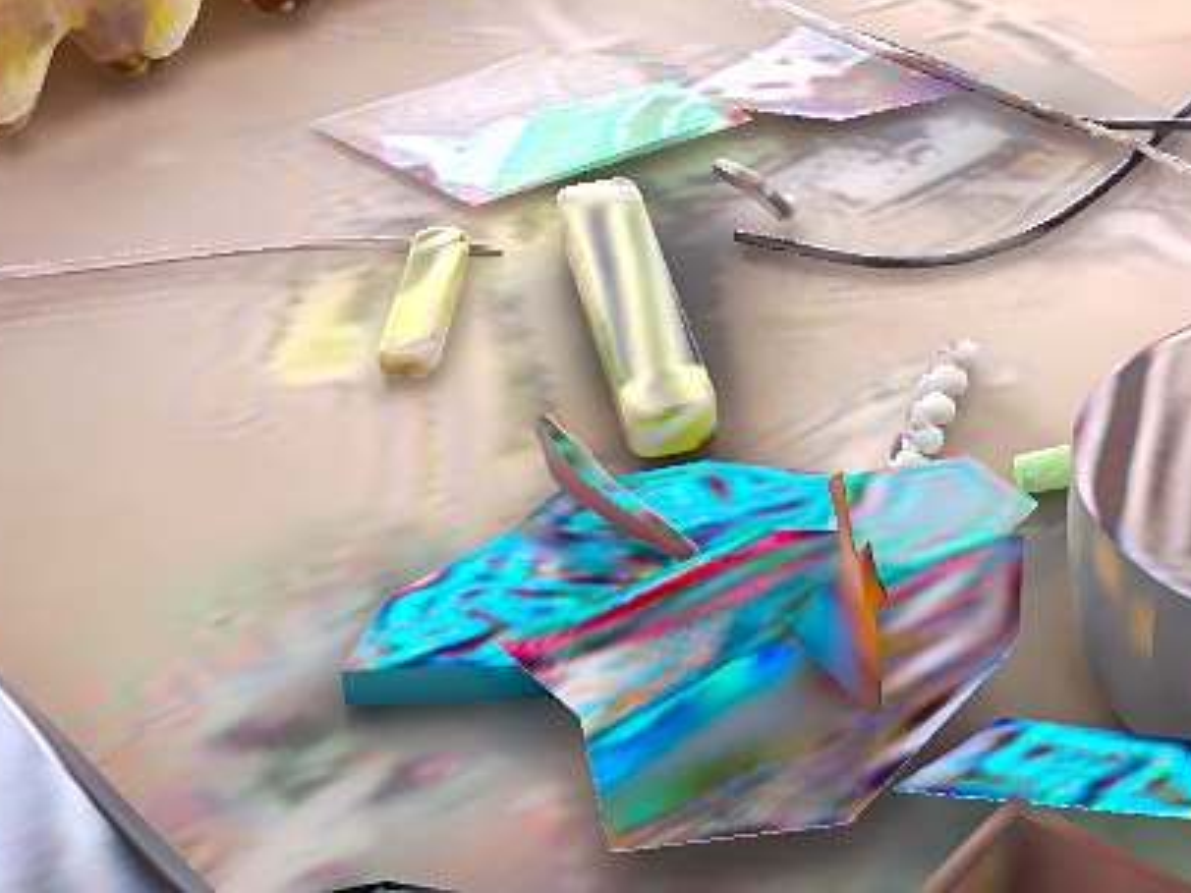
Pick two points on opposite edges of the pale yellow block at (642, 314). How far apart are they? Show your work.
Real size ≈ 2.3 cm
Edges: (592, 331), (680, 302)
Apparent size = √((680 - 592)² + (331 - 302)²) = 93 px
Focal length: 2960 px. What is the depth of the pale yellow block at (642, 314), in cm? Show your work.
Depth = focal length × real size / apparent size = 2960 × 2.3 / 93 = 73.2 cm
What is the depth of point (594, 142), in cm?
82.4
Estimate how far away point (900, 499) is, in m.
0.647
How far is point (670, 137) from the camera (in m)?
0.833
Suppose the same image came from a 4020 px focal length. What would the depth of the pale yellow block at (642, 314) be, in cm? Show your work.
Depth = focal length × real size / apparent size = 4020 × 2.3 / 93 = 99.4 cm
